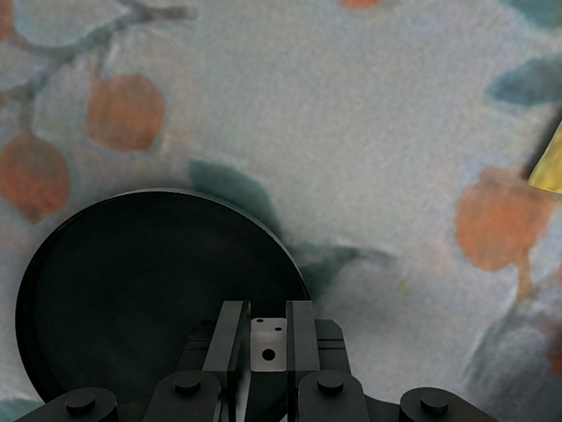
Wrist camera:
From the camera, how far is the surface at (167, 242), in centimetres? 15.9 centimetres
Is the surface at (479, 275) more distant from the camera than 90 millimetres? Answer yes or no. yes
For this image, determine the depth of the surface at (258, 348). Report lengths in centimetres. 14.8 centimetres
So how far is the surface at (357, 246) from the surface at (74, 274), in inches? 3.2 inches
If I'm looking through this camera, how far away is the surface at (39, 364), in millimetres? 167 millimetres
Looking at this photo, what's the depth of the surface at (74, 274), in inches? 6.4 inches
